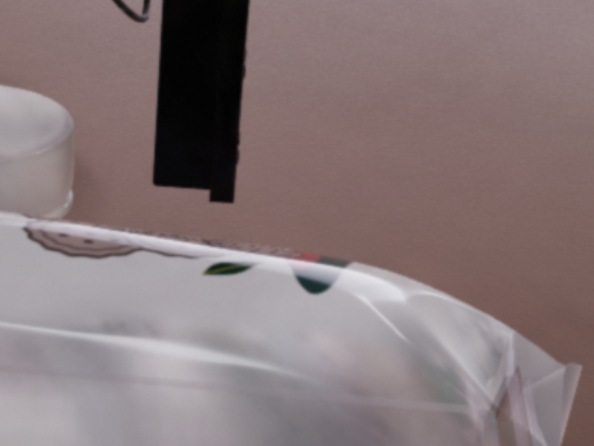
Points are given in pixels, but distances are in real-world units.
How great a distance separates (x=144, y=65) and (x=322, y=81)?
0.08 metres

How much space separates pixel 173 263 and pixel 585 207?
1.663 ft

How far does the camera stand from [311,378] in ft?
1.03

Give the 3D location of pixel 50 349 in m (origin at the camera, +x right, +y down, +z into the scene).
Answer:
(-0.037, 0.019, 0.311)

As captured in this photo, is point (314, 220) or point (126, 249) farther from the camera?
point (314, 220)

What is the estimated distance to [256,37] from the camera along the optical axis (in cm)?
96.9

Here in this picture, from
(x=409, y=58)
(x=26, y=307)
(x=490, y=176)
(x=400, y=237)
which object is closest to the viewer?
(x=26, y=307)

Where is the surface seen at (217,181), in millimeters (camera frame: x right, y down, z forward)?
(-15, -8, 386)

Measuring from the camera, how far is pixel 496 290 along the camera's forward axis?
738mm

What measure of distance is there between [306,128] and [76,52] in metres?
0.13

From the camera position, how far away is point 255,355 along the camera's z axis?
31.4 centimetres

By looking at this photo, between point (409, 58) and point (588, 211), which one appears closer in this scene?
point (588, 211)

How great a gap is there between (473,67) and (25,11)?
0.21m

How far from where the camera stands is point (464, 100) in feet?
2.99

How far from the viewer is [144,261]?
0.32 m

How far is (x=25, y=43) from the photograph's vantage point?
936mm

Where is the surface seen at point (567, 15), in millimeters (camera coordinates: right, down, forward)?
(135, -103, 1036)

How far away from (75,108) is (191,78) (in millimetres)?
494

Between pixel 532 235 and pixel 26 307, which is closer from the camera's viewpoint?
pixel 26 307

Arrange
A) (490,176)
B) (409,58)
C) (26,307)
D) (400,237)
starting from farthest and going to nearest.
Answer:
1. (409,58)
2. (490,176)
3. (400,237)
4. (26,307)

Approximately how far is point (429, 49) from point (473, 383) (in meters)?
0.66

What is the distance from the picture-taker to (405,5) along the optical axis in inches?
40.61

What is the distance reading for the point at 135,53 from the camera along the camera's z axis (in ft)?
3.06
